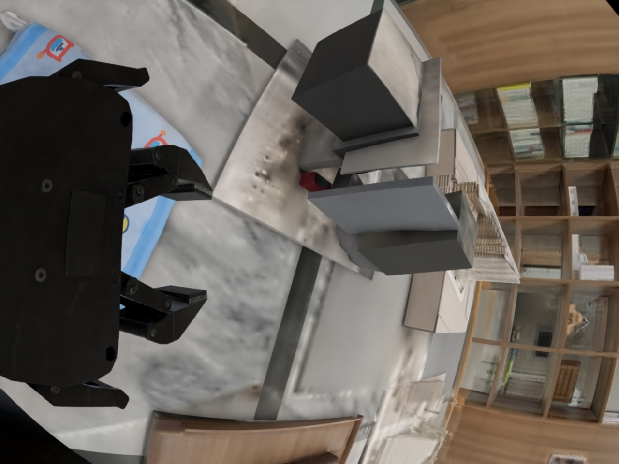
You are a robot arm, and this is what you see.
(1) How should I move, left or right, to get my gripper in line with the spot at pixel <337, 69>?
A) left
B) right
Solution: B) right
(2) What is the two-direction offset between the gripper axis and the spot at pixel <313, 182>?
A) 2.0 inches to the right and 3.3 inches up
B) 2.0 inches to the right and 3.3 inches down
C) 2.0 inches to the left and 3.3 inches down
D) 2.0 inches to the left and 3.3 inches up
Solution: A) 2.0 inches to the right and 3.3 inches up
(3) The gripper tips — how far from the spot at pixel <236, 439>?
A) 19.6 inches
B) 12.4 inches
Solution: B) 12.4 inches
(4) Tell me the along-axis distance from the gripper's tips to the spot at pixel <337, 69>.
A) 9.7 inches
B) 2.8 inches
C) 1.5 inches
D) 5.2 inches
Solution: B) 2.8 inches
(5) Report the depth value at the spot at pixel <313, 182>.
A) 14.6 inches
B) 21.1 inches
Solution: A) 14.6 inches
